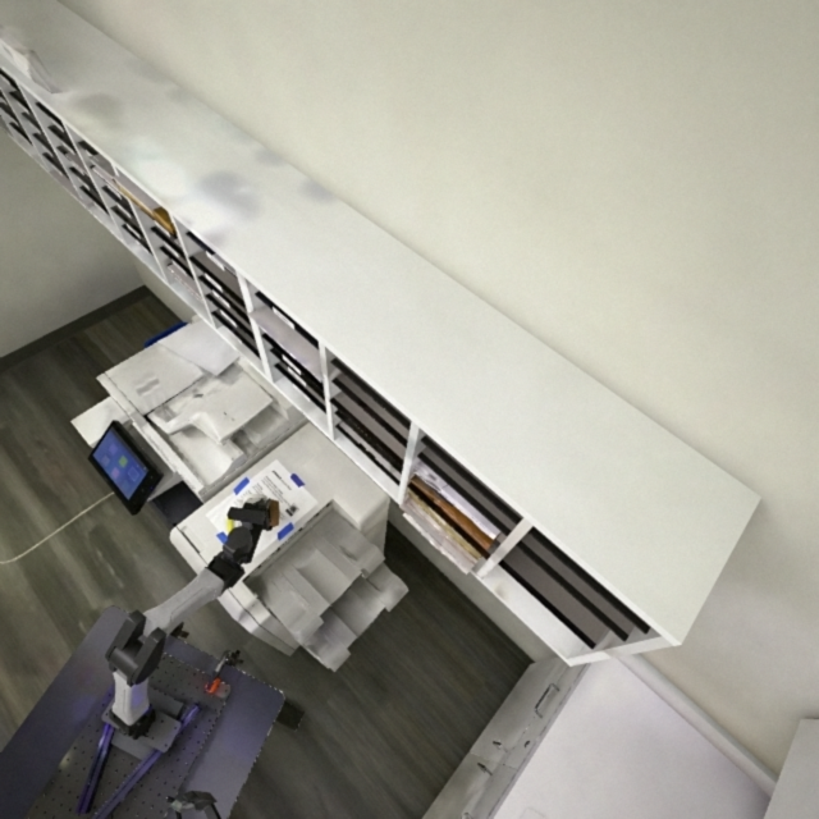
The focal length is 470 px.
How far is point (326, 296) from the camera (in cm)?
94.8
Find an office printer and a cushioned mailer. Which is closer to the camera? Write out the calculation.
Office printer: at (196, 440), depth ≈ 160.2 cm
Cushioned mailer: at (460, 516), depth ≈ 96.8 cm
Comparison: 96.8 < 160.2
Answer: cushioned mailer
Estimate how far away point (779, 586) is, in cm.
88.4
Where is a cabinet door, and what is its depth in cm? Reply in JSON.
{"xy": [462, 783], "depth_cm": 172.9}
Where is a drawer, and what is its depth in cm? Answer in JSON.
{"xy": [543, 718], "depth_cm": 150.0}
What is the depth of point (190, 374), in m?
1.601
